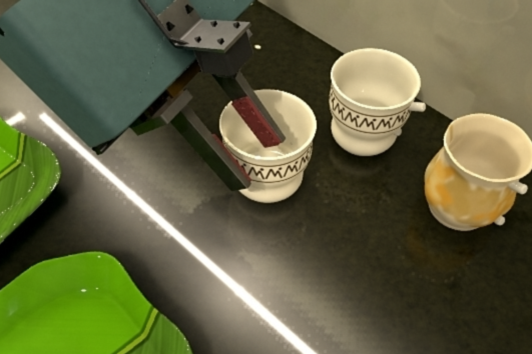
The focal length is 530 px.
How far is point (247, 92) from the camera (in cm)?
35.0
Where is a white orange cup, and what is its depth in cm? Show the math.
Location: (462, 198)
Endpoints: (451, 227), (507, 120)
Size in the image = sqrt((507 - 451)^2 + (227 - 120)^2) = 121 px
Actual size: about 8.5 cm
Distance = focal length * actual size / size in the image = 530 * 8.5 / 121 = 37.2 cm
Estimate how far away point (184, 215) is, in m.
0.406
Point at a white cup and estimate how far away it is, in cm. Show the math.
Location: (365, 113)
Endpoints: (372, 49), (381, 152)
Size in the image = sqrt((381 - 372)^2 + (152 - 49)^2) = 103 px
Actual size: about 8.2 cm
Distance = focal length * actual size / size in the image = 530 * 8.2 / 103 = 42.2 cm
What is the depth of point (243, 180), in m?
0.345
